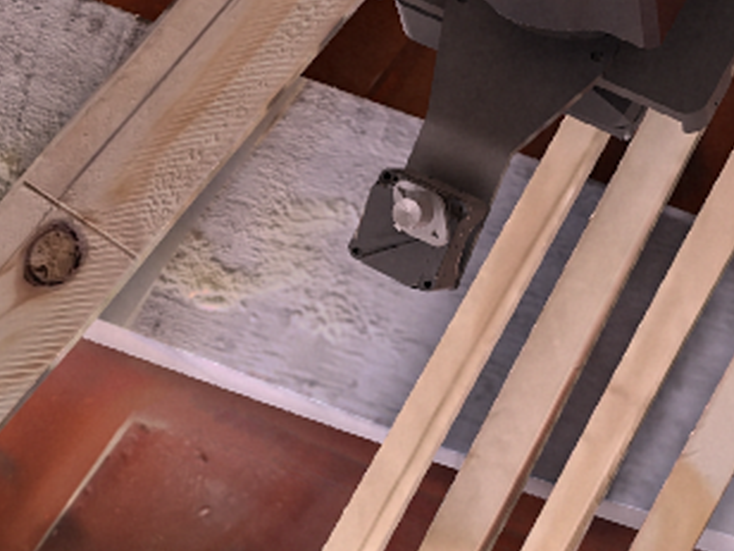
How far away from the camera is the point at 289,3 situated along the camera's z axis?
2.913ft

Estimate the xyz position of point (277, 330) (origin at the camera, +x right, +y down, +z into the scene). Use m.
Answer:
(-0.027, 0.016, 0.858)

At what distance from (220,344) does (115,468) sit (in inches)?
2.20

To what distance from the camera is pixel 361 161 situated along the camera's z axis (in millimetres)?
873

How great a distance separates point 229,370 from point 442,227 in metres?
0.148

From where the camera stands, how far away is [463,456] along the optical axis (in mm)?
844

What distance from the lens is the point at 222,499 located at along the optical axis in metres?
0.876

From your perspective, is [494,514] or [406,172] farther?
[494,514]

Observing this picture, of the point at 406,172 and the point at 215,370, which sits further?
the point at 215,370

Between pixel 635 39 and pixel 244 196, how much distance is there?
0.595 feet

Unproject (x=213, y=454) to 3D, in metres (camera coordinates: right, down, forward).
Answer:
(-0.047, 0.055, 0.880)

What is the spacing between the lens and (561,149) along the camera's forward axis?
2.792 feet

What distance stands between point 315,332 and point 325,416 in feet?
0.090

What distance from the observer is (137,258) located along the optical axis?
33.55 inches

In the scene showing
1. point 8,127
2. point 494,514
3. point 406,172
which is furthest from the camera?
point 8,127

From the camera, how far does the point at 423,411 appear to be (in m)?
0.828

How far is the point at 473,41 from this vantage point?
0.758 metres

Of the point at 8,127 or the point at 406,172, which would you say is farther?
the point at 8,127

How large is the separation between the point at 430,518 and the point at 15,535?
12.7 centimetres

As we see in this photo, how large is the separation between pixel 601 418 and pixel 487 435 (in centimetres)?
3.3

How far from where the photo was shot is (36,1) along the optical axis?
35.41 inches

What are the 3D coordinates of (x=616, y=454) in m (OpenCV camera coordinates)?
(0.072, 0.052, 0.832)

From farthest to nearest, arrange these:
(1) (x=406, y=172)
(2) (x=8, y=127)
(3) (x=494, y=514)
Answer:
(2) (x=8, y=127) > (3) (x=494, y=514) > (1) (x=406, y=172)
